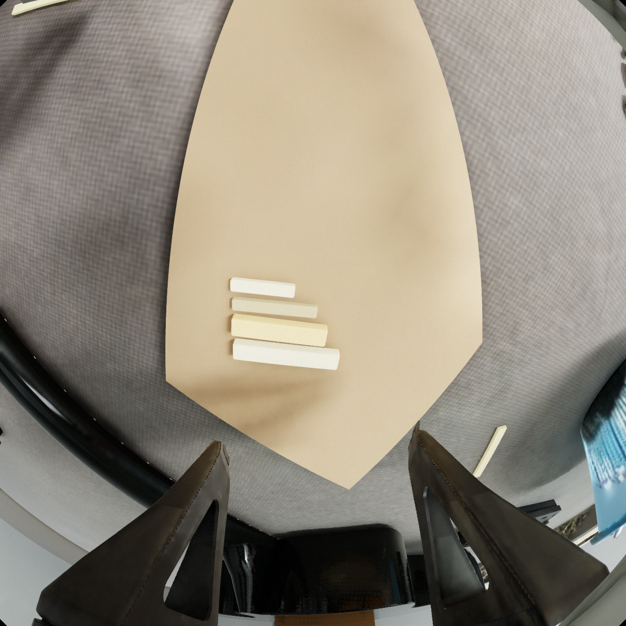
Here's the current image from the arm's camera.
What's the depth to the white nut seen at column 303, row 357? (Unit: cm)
The white nut seen at column 303, row 357 sits about 12.4 cm away.
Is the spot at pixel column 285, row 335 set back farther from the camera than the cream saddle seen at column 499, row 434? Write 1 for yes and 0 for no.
0
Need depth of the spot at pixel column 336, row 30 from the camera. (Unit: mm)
Depth: 69 mm.
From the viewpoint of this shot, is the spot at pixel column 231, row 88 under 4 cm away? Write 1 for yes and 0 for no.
0
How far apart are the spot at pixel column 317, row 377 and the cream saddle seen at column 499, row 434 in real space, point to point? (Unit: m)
Close to 0.163 m.
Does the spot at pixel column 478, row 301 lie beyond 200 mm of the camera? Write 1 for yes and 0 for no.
0
